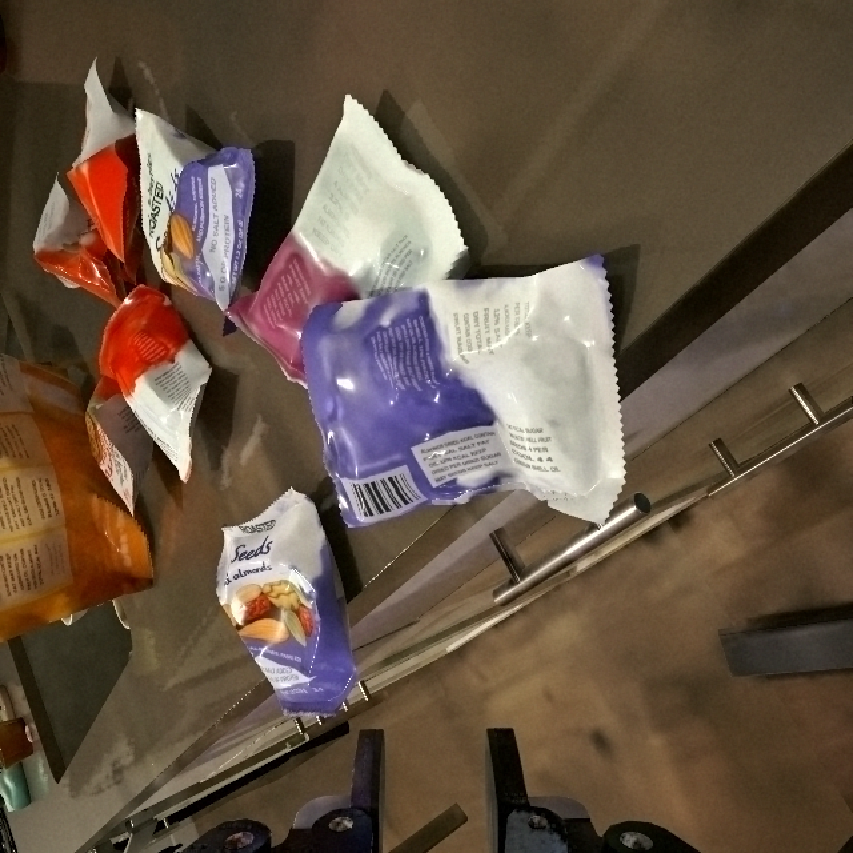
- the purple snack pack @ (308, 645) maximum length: 9.1 cm
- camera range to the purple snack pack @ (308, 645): 33.3 cm
